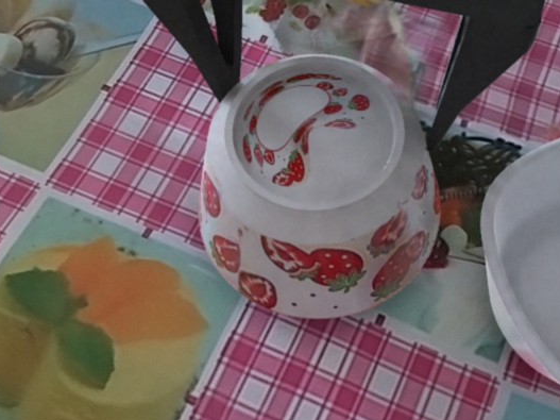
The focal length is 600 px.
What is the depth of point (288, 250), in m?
0.224
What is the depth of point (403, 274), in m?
0.260
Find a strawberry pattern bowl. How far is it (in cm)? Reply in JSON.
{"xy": [305, 130], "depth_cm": 22.9}
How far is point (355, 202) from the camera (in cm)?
21.6
